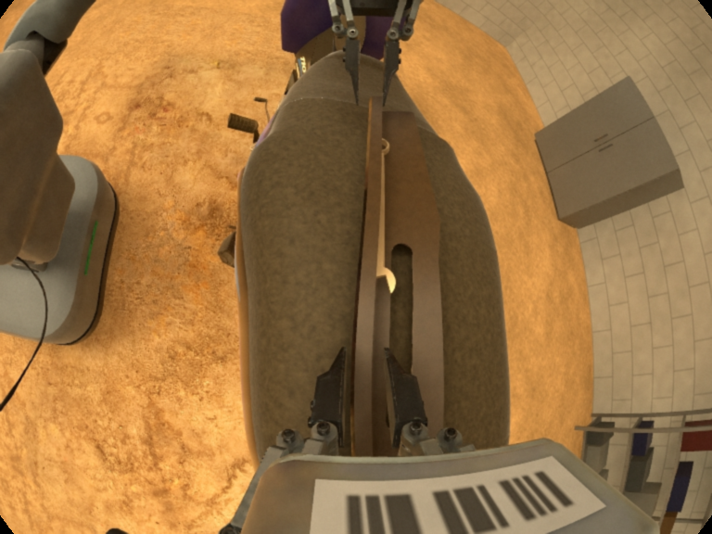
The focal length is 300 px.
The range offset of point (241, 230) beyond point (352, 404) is 0.116 m.
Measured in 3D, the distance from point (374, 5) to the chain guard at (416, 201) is 0.176 m.
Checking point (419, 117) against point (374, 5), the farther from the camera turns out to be point (419, 117).
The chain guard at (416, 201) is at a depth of 0.231 m.
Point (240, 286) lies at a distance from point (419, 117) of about 0.351 m.
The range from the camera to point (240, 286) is 0.279 m.
